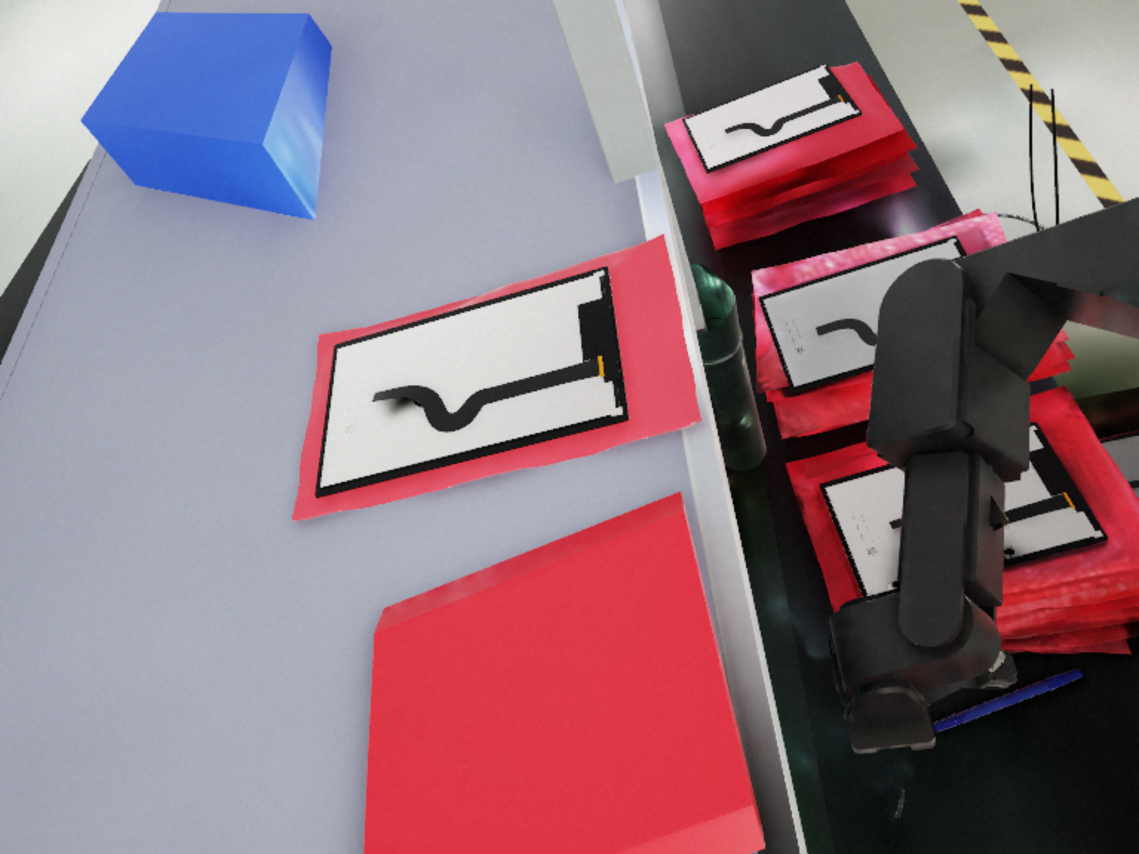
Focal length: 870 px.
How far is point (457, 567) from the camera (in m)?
0.546
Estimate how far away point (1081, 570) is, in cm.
80.2
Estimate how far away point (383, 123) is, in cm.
88.2
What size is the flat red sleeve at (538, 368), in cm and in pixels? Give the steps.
Real span ≈ 28.9 cm
Endpoints: (305, 434), (683, 328)
Apparent span = sqrt((683 - 305)^2 + (434 - 328)^2) = 393 px
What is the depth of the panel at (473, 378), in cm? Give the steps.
Real span ≈ 22.6 cm
Endpoints: (324, 416), (618, 343)
Apparent span = sqrt((618 - 324)^2 + (416 - 343)^2) = 303 px
Distance = focal length * real span / apparent span = 870 * 22.6 / 303 = 64.9 cm
